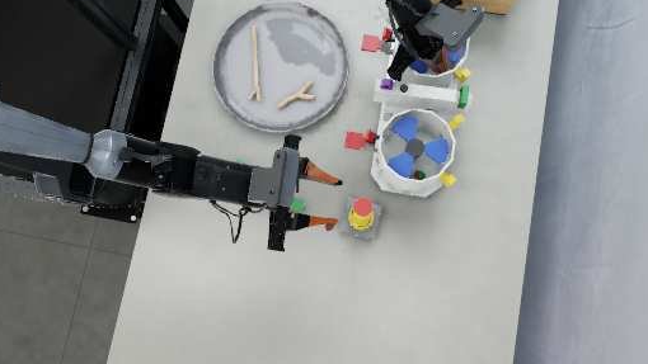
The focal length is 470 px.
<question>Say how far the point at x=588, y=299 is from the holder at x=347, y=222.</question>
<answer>39.4 centimeters</answer>
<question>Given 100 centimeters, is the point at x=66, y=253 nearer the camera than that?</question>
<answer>No</answer>
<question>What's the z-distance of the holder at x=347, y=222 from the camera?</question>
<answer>83.5 centimeters</answer>
